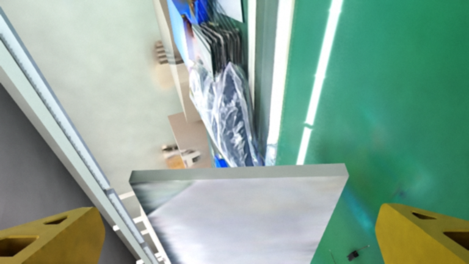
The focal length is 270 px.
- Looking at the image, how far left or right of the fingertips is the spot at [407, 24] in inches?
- Right by 6.5 inches
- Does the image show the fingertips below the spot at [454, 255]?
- No
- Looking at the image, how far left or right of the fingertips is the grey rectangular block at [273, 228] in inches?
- Right by 0.6 inches
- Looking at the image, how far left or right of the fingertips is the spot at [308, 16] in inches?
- Right by 4.2 inches
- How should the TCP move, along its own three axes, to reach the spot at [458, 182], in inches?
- Right by 8.3 inches, down by 3.9 inches, forward by 5.4 inches
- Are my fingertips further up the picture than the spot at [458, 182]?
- No
